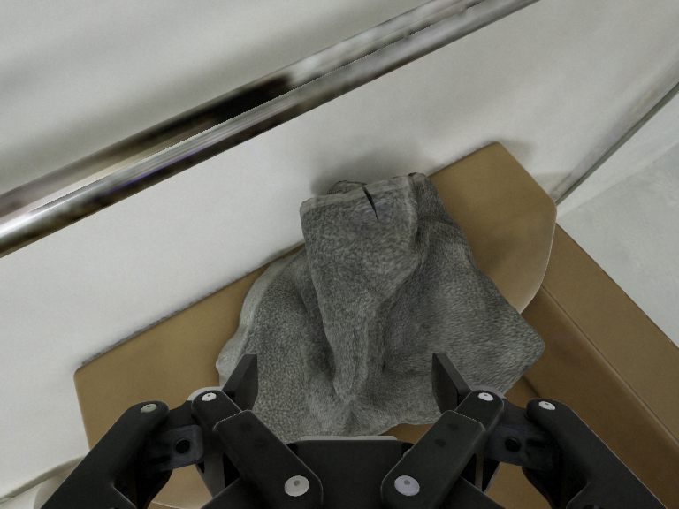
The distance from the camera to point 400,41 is 0.13 m.
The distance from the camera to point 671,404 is 0.44 m.
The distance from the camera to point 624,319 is 0.48 m.
